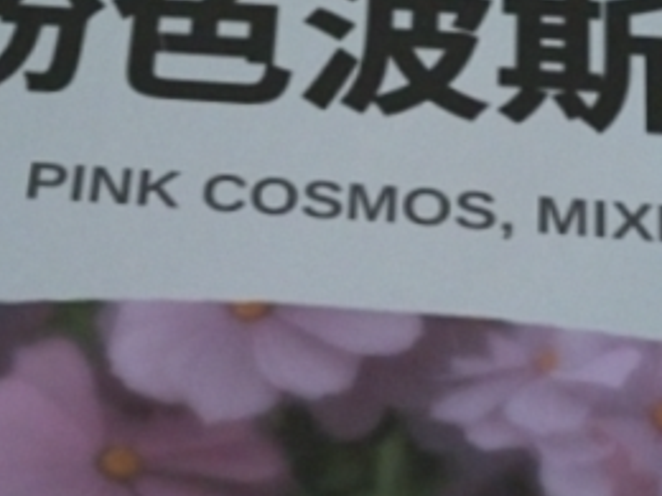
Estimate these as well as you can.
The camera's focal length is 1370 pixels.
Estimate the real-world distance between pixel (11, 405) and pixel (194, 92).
2.3 cm.
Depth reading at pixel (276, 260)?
8.4 cm.
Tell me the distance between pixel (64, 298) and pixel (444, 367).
2.3 cm.
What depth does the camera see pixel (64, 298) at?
8.4 cm.
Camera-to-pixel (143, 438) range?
8.0 cm.
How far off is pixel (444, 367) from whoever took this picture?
8.1 cm.
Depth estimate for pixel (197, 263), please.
8.4 cm.
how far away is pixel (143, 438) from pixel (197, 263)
1.1 cm.
